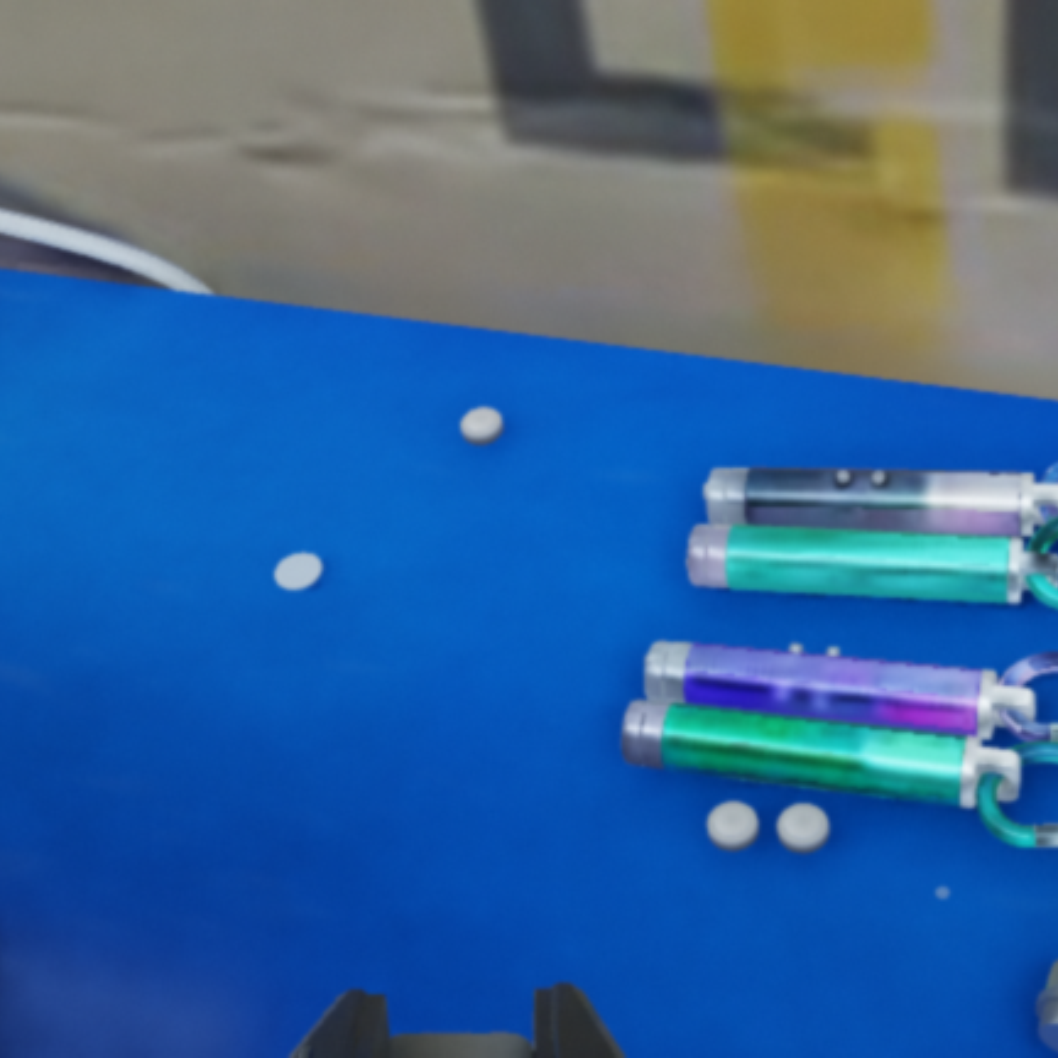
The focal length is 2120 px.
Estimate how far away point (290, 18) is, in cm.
46.3
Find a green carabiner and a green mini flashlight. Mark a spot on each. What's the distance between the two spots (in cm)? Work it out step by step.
Green carabiner: pixel (1056, 596), depth ≈ 40.3 cm
Green mini flashlight: pixel (794, 760), depth ≈ 37.9 cm
Difference in the image plane ≈ 5.9 cm
Depth difference = 40.3 − 37.9 = 2.4 cm
Total distance = √(difference in the image plane² + depth difference²) = √(5.9² + 2.4²) = 6.4 cm
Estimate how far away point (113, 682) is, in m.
0.431
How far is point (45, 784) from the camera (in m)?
0.415
